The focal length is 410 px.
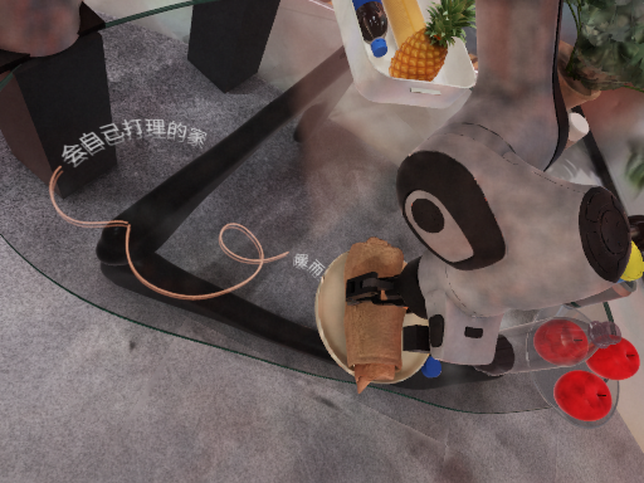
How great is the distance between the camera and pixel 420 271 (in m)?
0.425

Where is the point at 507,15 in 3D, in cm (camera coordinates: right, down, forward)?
(14.2, -17.3, 31.3)

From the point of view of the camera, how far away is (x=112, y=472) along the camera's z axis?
73.6 cm

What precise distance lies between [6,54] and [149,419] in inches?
25.47

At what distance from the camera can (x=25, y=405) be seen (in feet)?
2.375

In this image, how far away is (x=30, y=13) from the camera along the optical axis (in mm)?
521

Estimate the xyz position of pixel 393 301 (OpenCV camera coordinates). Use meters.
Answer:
(0.087, 0.073, 0.501)

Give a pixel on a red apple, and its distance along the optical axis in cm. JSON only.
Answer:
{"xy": [591, 400], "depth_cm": 61.8}

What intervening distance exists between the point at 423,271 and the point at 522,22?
232 mm

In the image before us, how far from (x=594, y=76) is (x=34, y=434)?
1.778 meters

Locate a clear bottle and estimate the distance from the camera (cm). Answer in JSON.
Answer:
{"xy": [552, 347], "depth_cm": 51.0}

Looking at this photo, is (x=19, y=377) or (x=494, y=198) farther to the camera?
(x=19, y=377)

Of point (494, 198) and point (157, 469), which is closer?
point (494, 198)

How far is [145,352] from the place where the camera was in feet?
2.709

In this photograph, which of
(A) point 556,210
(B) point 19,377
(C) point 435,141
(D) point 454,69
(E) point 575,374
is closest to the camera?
(A) point 556,210

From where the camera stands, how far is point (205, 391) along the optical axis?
84.2 cm

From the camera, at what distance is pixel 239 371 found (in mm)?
881

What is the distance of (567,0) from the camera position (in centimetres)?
130.8

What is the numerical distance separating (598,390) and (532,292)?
45.5 cm
